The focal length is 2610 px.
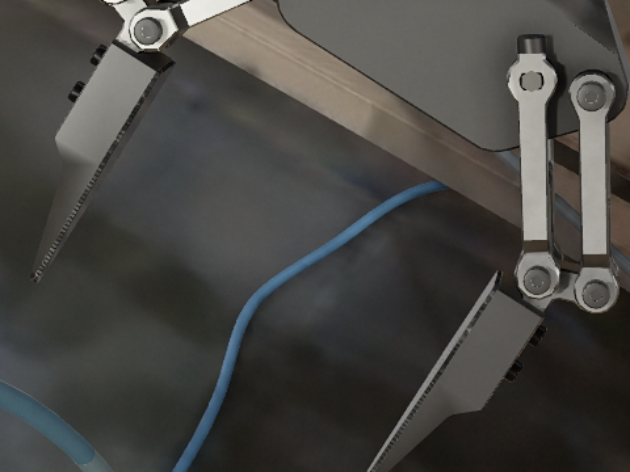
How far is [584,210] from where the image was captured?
22.39 inches

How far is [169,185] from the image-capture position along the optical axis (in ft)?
6.779

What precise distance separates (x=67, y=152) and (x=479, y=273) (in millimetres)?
1442

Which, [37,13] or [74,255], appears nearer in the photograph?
[74,255]

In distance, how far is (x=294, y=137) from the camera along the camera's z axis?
6.947 ft

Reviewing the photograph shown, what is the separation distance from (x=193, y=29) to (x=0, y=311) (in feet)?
0.933

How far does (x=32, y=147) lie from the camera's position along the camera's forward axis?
2.087 meters

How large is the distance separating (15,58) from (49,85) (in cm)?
4.5

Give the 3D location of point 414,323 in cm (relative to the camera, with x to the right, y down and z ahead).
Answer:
(7.5, 6.6, 197.6)

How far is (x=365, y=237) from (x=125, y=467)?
0.990 ft

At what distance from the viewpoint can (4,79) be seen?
214.4 cm

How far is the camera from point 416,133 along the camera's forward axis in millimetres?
1747

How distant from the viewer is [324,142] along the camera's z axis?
2115mm

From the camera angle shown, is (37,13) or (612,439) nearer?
(612,439)

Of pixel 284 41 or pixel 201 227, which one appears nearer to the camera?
pixel 284 41

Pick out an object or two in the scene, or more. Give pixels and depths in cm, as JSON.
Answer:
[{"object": "blue air hose", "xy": [32, 409], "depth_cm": 89.3}]

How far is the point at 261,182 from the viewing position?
2.076 m

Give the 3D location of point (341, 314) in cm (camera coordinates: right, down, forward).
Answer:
(2.0, 5.9, 197.8)
